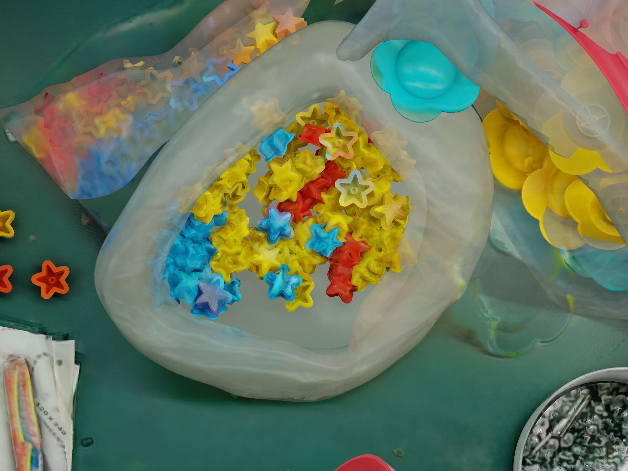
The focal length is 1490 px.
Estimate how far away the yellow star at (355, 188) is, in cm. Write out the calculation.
True size ≈ 2.6 cm
Edge pixels: (351, 171), (360, 208)
Apparent size = √((360 − 351)² + (208 − 171)²) = 38 px
Depth = focal length × true size / apparent size = 1490 × 2.6 / 38 = 101.9 cm
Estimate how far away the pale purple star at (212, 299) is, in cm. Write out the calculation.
True size ≈ 2.6 cm
Edge pixels: (210, 313), (218, 276)
Apparent size = √((218 − 210)² + (313 − 276)²) = 38 px
Depth = focal length × true size / apparent size = 1490 × 2.6 / 38 = 101.9 cm
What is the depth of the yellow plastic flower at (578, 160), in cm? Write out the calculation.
True size ≈ 3.4 cm
Edge pixels: (553, 162), (603, 159)
Apparent size = √((603 − 553)² + (162 − 159)²) = 50 px
Depth = focal length × true size / apparent size = 1490 × 3.4 / 50 = 101.3 cm
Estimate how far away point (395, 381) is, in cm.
106.6
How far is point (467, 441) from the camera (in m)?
1.062
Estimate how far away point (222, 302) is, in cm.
103.3
